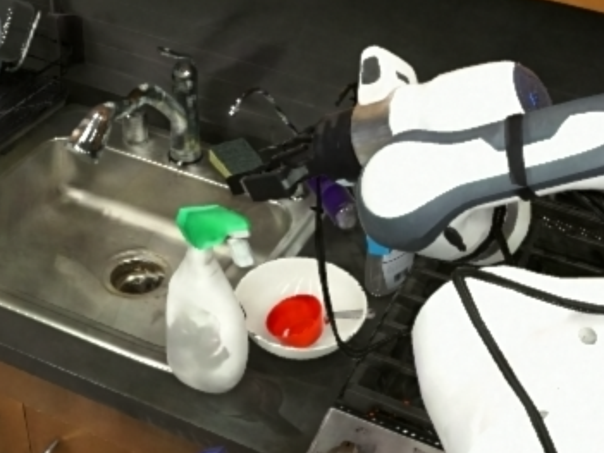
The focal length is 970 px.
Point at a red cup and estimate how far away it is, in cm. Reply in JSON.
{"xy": [303, 326], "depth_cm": 132.2}
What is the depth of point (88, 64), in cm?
180.8
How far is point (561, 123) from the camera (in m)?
0.721
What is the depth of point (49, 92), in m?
1.779
